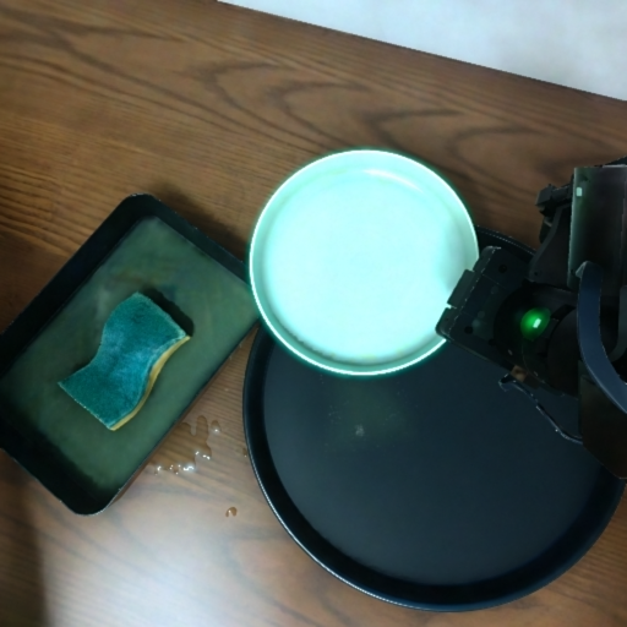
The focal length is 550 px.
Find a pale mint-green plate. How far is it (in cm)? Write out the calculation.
Position in the image: (408, 238)
Opposite edges: (318, 364), (401, 156)
Apparent size = sqrt((401 - 318)**2 + (364 - 156)**2) = 224 px
Physical size ~ 18.6 cm
Distance = focal length * physical size / apparent size = 550 * 18.6 / 224 = 45.7 cm
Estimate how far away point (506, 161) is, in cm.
60.0
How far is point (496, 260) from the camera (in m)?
0.341
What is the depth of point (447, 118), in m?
0.614
